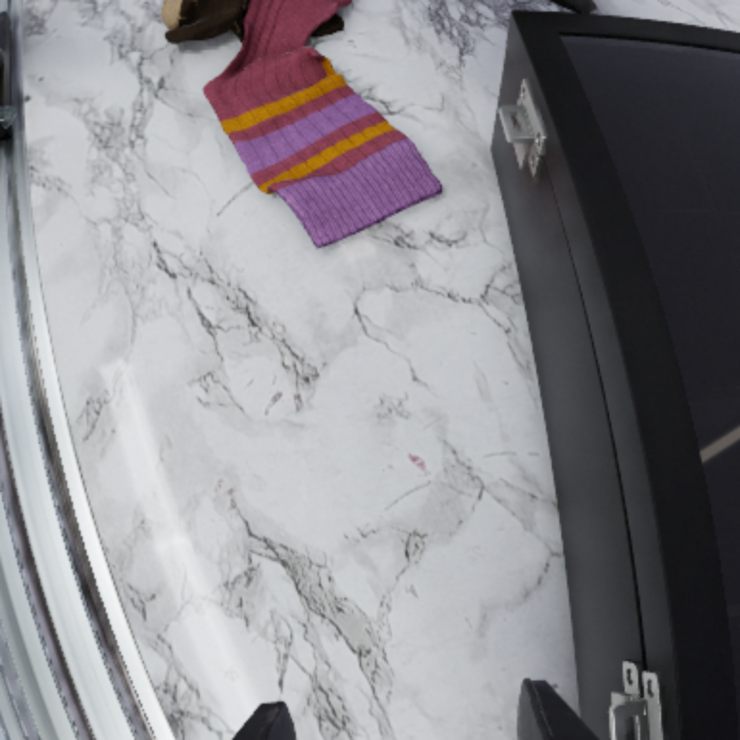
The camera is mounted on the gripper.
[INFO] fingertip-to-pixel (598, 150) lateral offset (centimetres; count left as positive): -7.6
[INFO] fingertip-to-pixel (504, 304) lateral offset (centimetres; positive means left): -5.7
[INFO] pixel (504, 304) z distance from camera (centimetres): 28.5
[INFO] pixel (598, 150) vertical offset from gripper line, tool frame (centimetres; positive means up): 9.5
